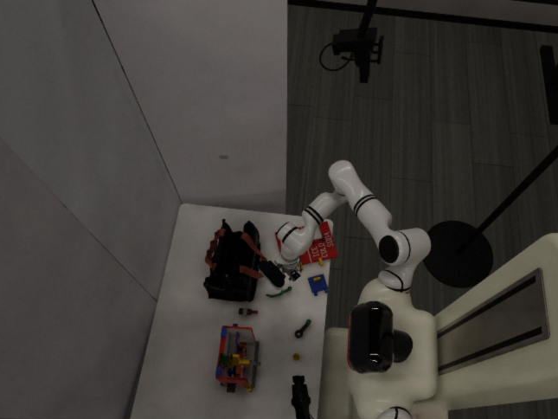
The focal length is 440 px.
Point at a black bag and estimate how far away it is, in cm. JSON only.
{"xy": [227, 283], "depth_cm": 142.8}
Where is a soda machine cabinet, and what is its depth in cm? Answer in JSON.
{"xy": [250, 381], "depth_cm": 144.9}
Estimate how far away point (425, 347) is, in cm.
103.2
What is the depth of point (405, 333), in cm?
99.1
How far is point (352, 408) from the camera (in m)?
1.824
